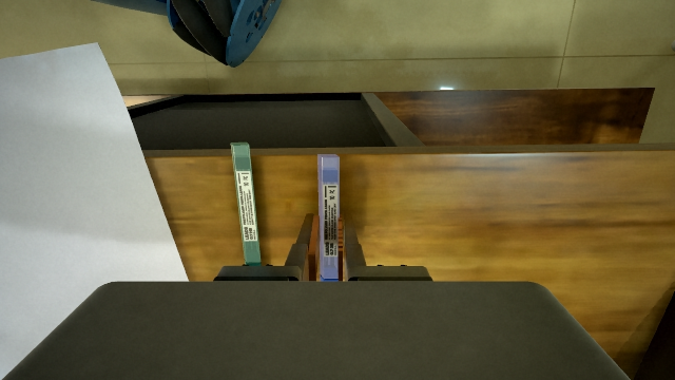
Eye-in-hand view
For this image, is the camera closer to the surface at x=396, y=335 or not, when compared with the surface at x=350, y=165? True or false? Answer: True.
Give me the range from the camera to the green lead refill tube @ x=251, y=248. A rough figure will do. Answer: 19 cm.
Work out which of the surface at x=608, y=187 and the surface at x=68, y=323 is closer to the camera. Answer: The surface at x=68, y=323.
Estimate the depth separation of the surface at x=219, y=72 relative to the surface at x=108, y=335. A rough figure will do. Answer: 51 cm.
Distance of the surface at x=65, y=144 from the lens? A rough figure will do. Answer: 18 cm.
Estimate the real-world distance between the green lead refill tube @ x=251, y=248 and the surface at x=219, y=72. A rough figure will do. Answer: 48 cm.
